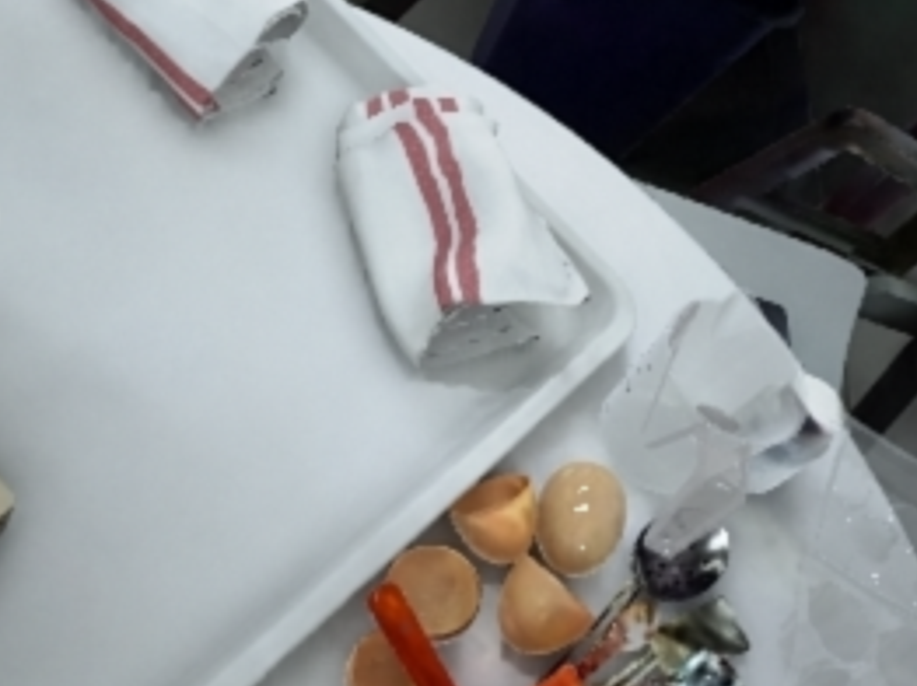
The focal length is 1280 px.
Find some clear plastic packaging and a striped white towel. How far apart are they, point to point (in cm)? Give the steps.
Clear plastic packaging: pixel (890, 512), depth ≈ 71.4 cm
Striped white towel: pixel (439, 169), depth ≈ 71.0 cm
Offset across the image ≈ 31.7 cm
Depth offset = 71.4 - 71.0 = 0.4 cm
Distance = √(offset across the image² + depth offset²) = √(31.7² + 0.4²) = 31.7 cm
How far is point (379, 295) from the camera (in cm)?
69.5
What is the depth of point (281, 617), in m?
0.56
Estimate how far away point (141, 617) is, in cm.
56.3
